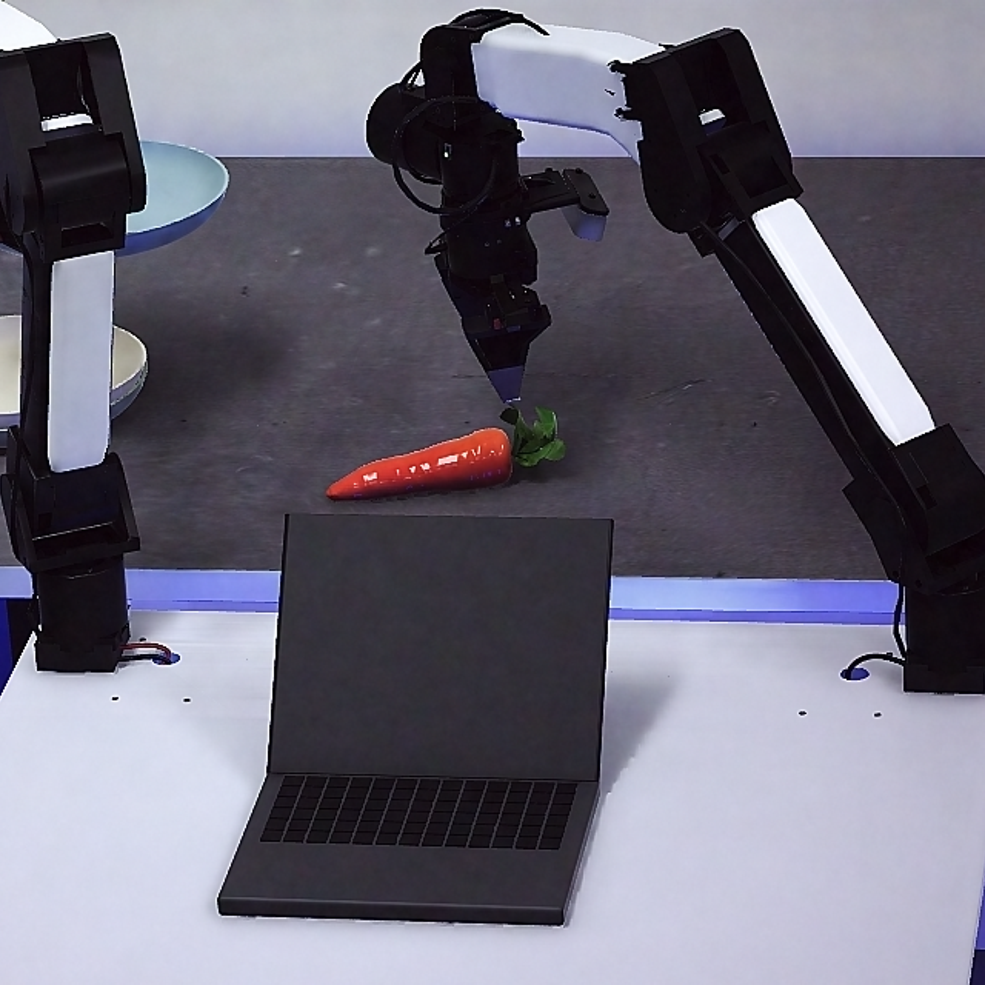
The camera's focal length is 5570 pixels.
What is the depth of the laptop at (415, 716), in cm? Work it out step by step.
Actual span: about 22.0 cm
Endpoints: (271, 709), (603, 726)
Span in the image = sqrt((603 - 271)^2 + (726 - 709)^2) = 332 px
Depth = focal length * actual span / span in the image = 5570 * 22.0 / 332 = 369.1 cm
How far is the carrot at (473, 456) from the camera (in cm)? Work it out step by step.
Actual span: about 14.6 cm
Endpoints: (371, 500), (557, 422)
Span in the image = sqrt((557 - 371)^2 + (500 - 422)^2) = 202 px
Depth = focal length * actual span / span in the image = 5570 * 14.6 / 202 = 402.6 cm
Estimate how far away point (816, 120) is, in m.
4.554
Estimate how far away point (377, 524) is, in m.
3.680
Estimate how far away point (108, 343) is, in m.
3.709
